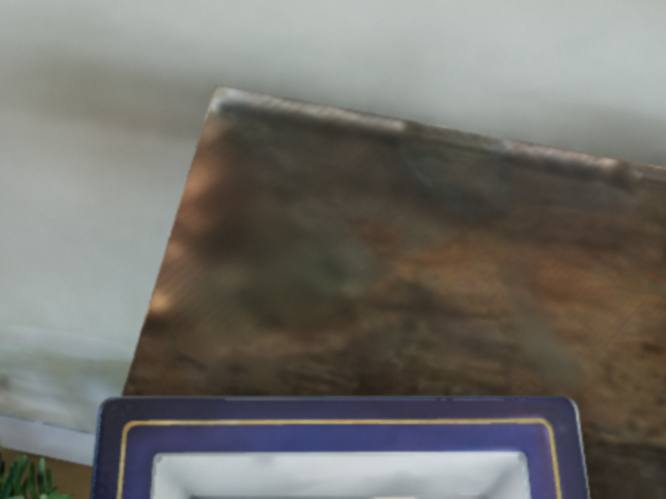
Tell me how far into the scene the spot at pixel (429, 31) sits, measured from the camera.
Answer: 29.8cm
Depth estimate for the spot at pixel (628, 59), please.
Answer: 29.1cm
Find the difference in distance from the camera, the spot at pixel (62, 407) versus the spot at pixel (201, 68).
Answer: 50.0cm
